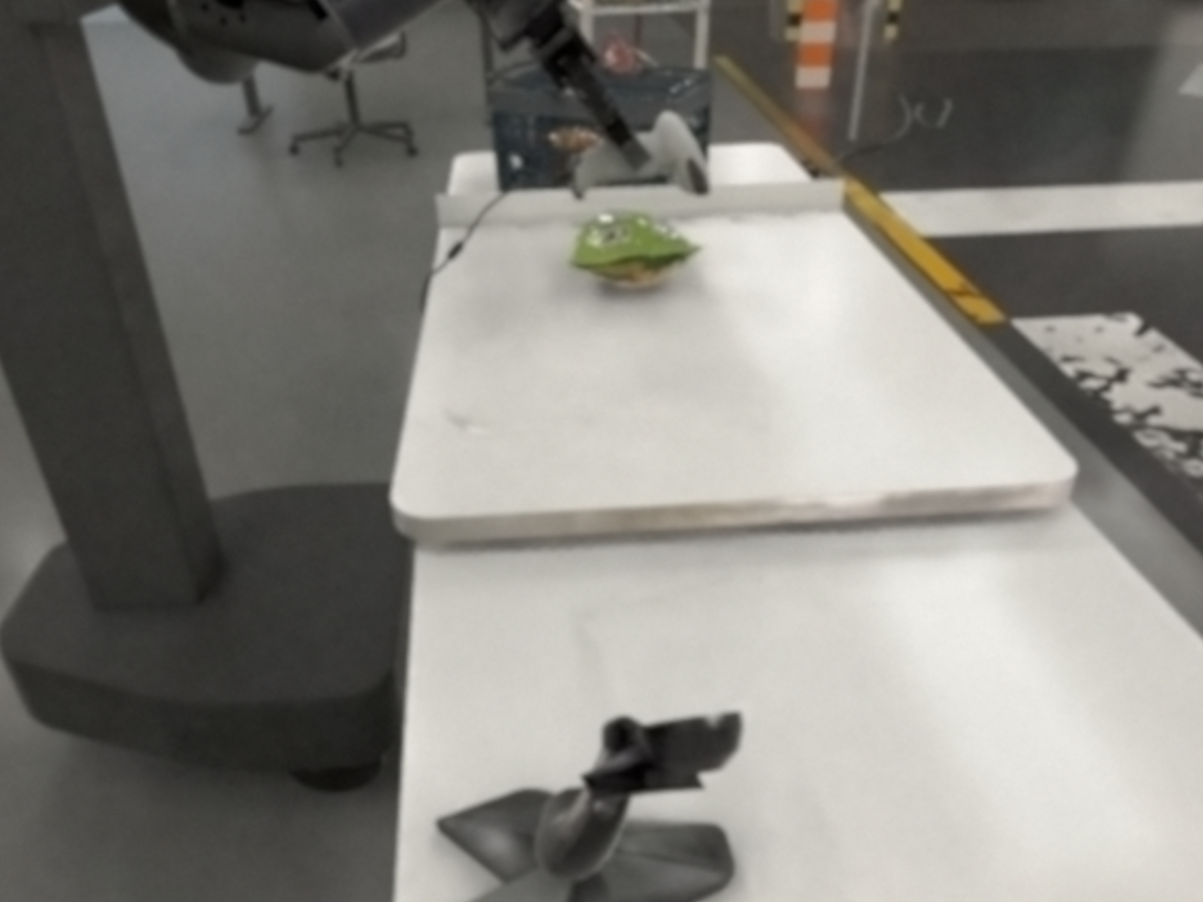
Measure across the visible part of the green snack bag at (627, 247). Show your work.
True size ≈ 12.7 cm
Edge pixels: (582, 230), (679, 267)
Apparent size = √((679 - 582)² + (267 - 230)²) = 104 px
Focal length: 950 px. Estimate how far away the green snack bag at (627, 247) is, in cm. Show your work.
Distance from the camera = focal length · true size / apparent size = 950 · 12.7 / 104 = 116.0 cm
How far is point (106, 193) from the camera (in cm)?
115.6
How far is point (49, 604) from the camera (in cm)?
143.6
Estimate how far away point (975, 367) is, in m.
1.002
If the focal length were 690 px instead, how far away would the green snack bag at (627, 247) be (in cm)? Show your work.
Distance from the camera = focal length · true size / apparent size = 690 · 12.7 / 104 = 84.3 cm
